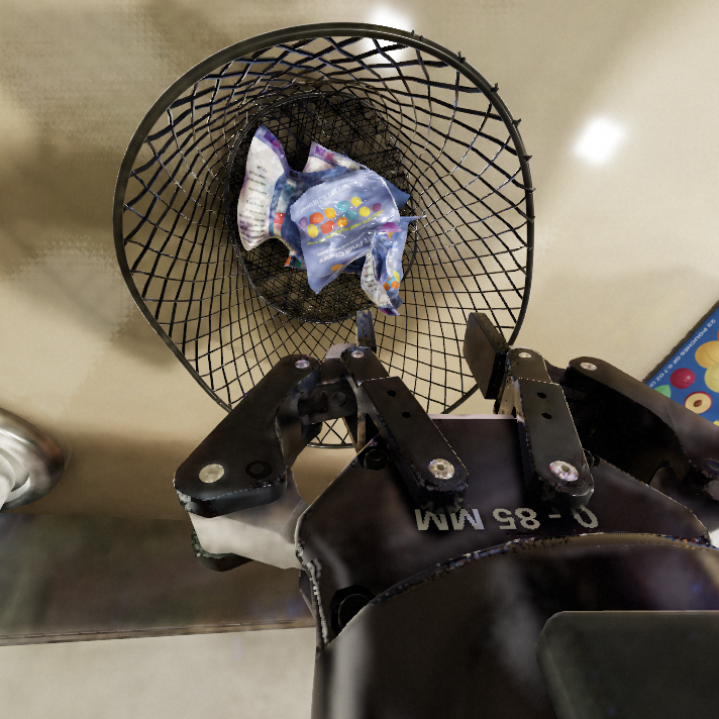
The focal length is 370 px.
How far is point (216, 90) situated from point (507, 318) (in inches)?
10.89

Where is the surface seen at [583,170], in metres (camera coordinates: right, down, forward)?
(0.156, -0.132, 0.258)

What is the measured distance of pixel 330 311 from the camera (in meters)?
0.295

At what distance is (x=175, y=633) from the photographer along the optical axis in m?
0.382

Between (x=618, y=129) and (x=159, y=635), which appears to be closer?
(x=618, y=129)

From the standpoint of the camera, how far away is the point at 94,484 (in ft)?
1.260

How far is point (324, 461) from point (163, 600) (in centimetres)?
22.1

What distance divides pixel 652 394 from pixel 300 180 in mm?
196

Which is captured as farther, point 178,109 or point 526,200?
point 178,109

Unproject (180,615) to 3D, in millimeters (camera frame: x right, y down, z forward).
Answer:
(-188, 270, 391)

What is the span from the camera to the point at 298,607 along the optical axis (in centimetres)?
43.6

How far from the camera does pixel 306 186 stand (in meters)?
0.211

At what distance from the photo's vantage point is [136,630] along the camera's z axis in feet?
1.219

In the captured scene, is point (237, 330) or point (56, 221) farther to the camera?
point (237, 330)

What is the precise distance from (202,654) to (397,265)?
43.3cm

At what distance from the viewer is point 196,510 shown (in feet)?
0.251

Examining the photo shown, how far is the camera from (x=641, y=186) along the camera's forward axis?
0.893 feet
